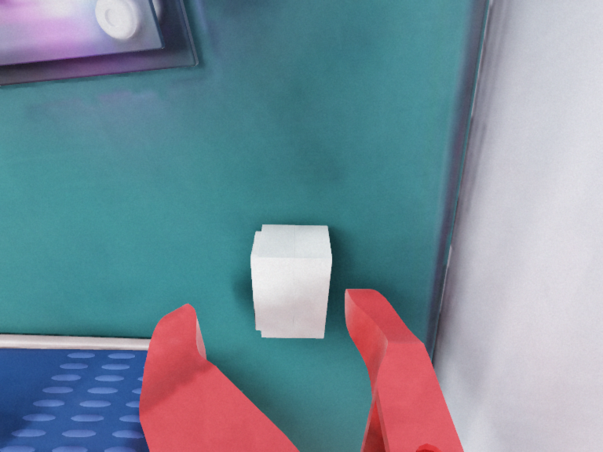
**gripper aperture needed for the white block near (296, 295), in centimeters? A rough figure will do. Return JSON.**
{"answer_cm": 2}

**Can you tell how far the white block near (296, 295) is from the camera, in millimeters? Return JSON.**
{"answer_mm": 90}

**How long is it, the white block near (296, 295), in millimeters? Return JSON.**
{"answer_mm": 35}

